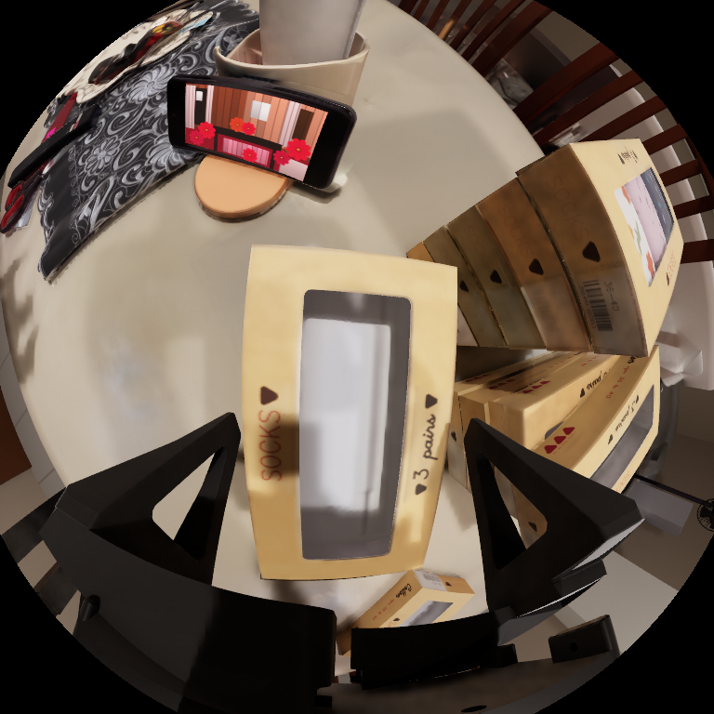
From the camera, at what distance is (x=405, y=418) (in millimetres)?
124

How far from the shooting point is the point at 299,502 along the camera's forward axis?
0.384 feet

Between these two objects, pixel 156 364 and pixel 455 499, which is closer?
pixel 156 364

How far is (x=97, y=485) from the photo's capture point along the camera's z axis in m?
0.041

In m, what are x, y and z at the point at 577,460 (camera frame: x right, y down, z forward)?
(0.124, 0.058, 0.111)

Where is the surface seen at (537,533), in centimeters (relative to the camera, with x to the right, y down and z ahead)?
(11.7, 11.4, 12.5)

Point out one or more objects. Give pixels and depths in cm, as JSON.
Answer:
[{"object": "black smartphone", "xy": [293, 146], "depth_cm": 16.2}]

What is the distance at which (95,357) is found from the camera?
0.586ft

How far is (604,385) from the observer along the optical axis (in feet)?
0.482

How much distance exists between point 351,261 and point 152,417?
0.221m

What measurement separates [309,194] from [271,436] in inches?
7.95

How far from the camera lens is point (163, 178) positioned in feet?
0.590

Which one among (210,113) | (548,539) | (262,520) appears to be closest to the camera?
(548,539)

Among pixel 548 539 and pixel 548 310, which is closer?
pixel 548 539

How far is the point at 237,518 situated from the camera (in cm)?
21.4

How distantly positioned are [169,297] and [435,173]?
0.917ft

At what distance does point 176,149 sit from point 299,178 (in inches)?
5.63

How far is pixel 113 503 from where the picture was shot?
1.50 inches
